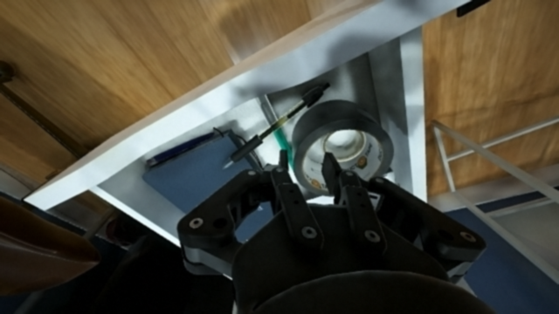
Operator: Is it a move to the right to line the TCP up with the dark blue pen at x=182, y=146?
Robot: nope
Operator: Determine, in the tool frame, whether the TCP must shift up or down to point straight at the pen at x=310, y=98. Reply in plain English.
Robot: For pointing at the pen at x=310, y=98, the required vertical shift in the end effector's frame is up.
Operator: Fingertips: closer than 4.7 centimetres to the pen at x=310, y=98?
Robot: nope
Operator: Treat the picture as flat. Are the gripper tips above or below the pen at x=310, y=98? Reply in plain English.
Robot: In the picture, the gripper tips are below the pen at x=310, y=98.
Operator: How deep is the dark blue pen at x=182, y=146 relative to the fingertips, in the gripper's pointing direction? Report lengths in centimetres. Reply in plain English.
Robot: Projected onto the approach axis, the distance from the fingertips to the dark blue pen at x=182, y=146 comes to 5.3 centimetres.
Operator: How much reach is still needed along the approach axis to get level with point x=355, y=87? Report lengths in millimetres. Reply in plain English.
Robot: Only counting the approach direction, point x=355, y=87 is forward of the fingertip plane by 47 millimetres.
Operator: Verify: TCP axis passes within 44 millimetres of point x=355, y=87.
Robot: nope
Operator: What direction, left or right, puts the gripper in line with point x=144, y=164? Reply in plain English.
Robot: From the hand's current position, point x=144, y=164 is to the left.
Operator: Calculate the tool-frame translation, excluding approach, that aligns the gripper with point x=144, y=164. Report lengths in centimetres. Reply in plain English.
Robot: The alignment correction needed for point x=144, y=164 in the gripper's own frame is 20.5 centimetres to the left and 4.0 centimetres down.
